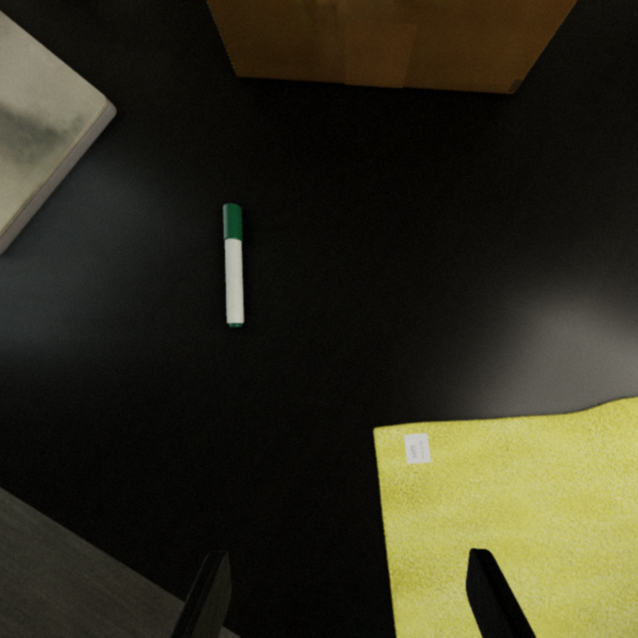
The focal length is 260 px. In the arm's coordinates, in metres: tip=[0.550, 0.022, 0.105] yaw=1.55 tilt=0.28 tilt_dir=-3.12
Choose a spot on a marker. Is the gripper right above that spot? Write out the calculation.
Marker: pixel (234, 311)
Spot straight below the gripper: (345, 414)
Offset right in the image ≈ -0.116 m
Offset up in the image ≈ 0.109 m
Image right, in the arm's axes = (cos(yaw), sin(yaw)) = (cos(1.55), sin(1.55)) = (0.021, 1.000)
Image up, in the arm's axes = (-sin(yaw), cos(yaw)) = (-1.000, 0.021)
Move = offset right × image right + offset up × image up = -0.116 × (0.021, 1.000) + 0.109 × (-1.000, 0.021) = (-0.111, -0.114) m
Target = tip + move = (0.550, 0.022) + (-0.111, -0.114) = (0.439, -0.092) m
Distance to move = √((-0.111)² + (-0.114)²) = 0.159 m
Lined up (within 0.02 m)? 0.159 ≥ 0.02, so no
